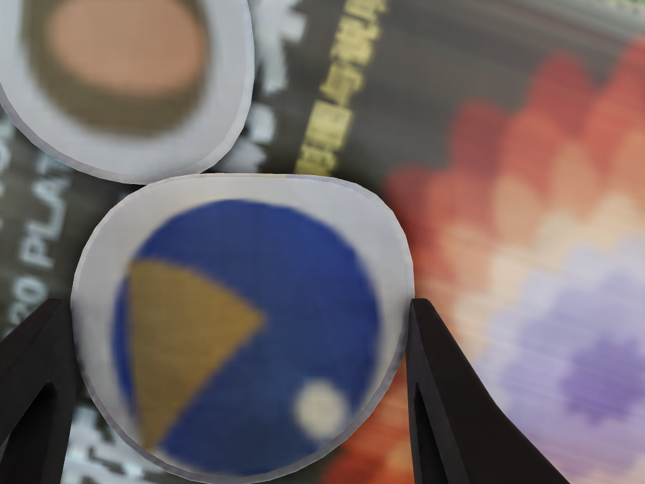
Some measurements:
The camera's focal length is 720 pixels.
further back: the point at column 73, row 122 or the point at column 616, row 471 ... the point at column 616, row 471
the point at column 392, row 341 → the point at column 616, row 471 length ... 77 mm
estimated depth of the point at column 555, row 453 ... 170 mm
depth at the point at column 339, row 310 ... 133 mm
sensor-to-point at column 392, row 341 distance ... 135 mm
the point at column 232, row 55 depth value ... 140 mm
